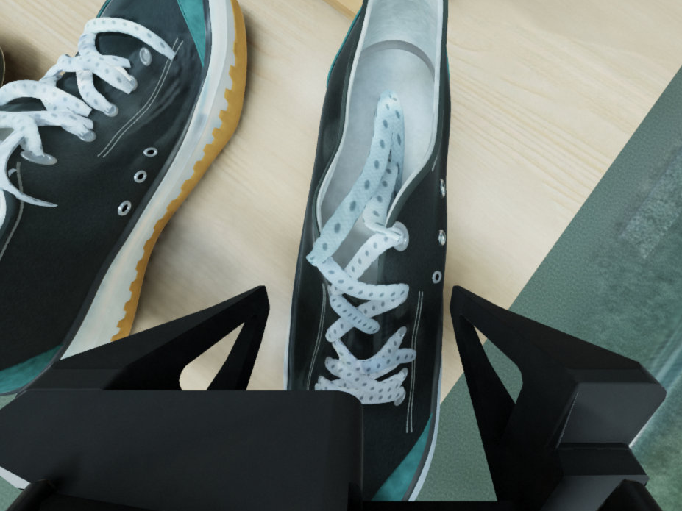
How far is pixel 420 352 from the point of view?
13.1 centimetres

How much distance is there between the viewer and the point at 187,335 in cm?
8.6

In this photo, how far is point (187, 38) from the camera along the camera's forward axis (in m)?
0.159

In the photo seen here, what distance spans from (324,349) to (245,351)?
33mm

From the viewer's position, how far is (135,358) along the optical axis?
2.83 inches

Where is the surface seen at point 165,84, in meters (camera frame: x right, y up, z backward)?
(-0.087, 0.088, -0.156)

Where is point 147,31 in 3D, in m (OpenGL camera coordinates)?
(-0.092, 0.110, -0.150)

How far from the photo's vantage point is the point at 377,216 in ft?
0.313

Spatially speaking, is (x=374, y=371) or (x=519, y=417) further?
(x=374, y=371)

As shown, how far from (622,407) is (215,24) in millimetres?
230

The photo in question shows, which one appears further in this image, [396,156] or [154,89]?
[154,89]

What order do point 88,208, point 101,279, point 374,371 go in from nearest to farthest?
point 374,371 < point 88,208 < point 101,279

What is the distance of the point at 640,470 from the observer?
2.20 inches

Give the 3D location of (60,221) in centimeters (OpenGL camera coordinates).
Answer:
(-11.5, 1.4, -13.4)

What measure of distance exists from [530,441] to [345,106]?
0.128 m

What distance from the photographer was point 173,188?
18.0cm

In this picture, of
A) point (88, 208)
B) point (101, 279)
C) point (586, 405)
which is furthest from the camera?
point (101, 279)

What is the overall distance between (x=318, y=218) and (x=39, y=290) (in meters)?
0.128

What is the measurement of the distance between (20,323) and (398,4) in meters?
0.210

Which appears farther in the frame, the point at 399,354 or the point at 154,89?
the point at 154,89

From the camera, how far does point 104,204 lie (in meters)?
0.144

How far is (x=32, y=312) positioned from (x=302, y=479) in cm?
15.2

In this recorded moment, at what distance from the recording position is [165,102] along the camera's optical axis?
15.7 centimetres
